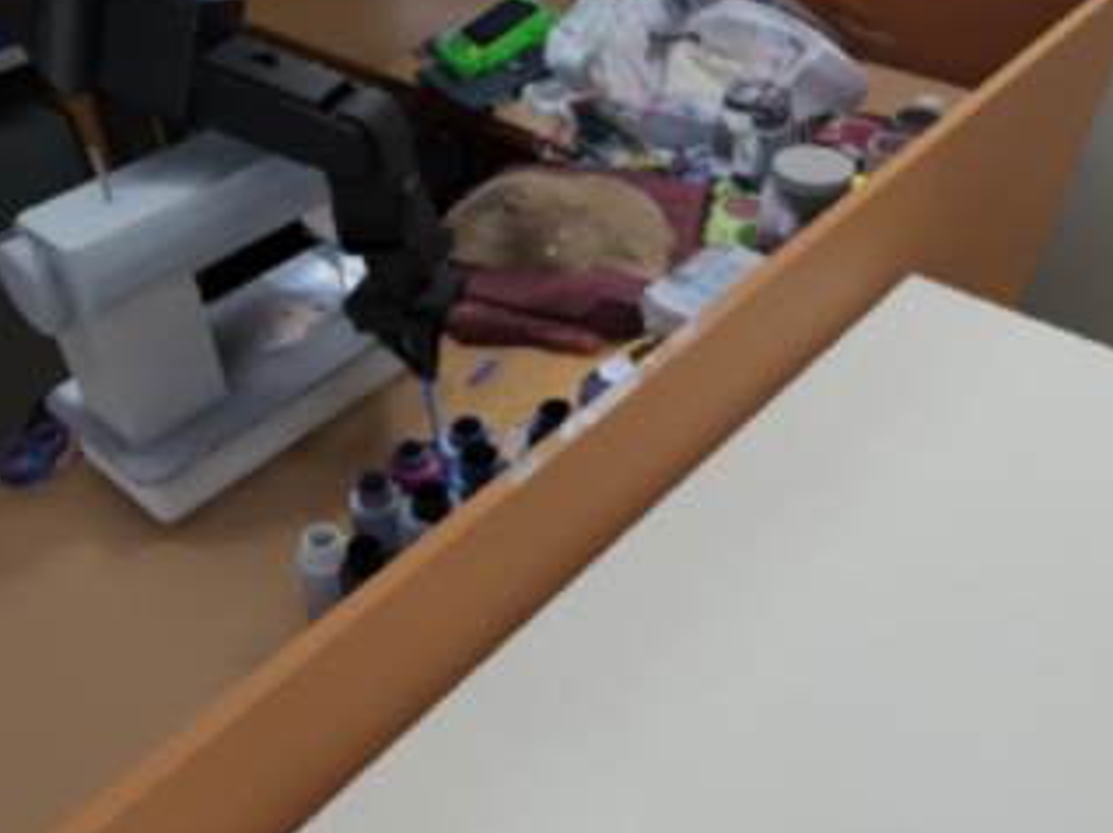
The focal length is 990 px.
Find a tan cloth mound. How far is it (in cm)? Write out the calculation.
Pixel: (621, 218)
Edges: (448, 212), (671, 232)
Size in pixels = sqrt((671 - 448)^2 + (232 - 212)^2) = 224 px
Real size ≈ 27.5 cm
Distance = focal length * real size / size in pixels = 990 * 27.5 / 224 = 121.5 cm
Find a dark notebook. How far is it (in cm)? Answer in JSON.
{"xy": [474, 99], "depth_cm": 150.8}
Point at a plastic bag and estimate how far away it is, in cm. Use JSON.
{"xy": [635, 68], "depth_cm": 131.7}
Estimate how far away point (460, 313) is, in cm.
111.3
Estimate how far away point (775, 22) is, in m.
1.300
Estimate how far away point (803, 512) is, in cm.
84.6
